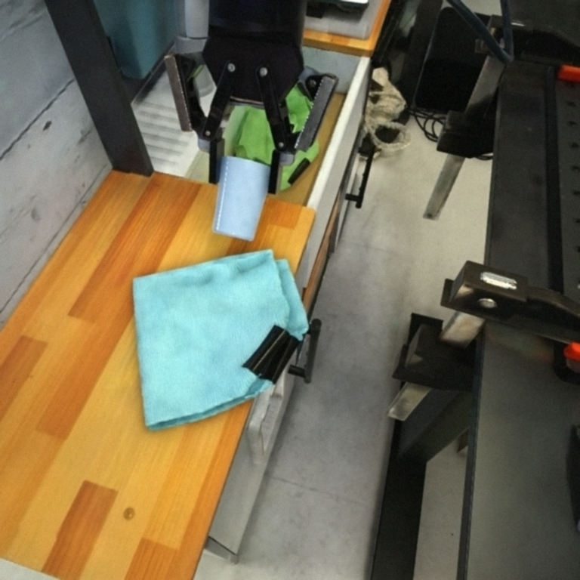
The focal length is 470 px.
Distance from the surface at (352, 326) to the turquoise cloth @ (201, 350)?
28.0 inches
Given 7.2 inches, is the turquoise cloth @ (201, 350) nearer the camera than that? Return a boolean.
False
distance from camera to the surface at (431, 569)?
33.2 inches
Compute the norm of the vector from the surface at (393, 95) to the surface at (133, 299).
49.0 inches
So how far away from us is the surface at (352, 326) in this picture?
43.2 inches
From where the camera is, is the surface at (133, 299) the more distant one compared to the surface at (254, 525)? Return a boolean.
False
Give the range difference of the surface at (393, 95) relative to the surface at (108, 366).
40.1 inches
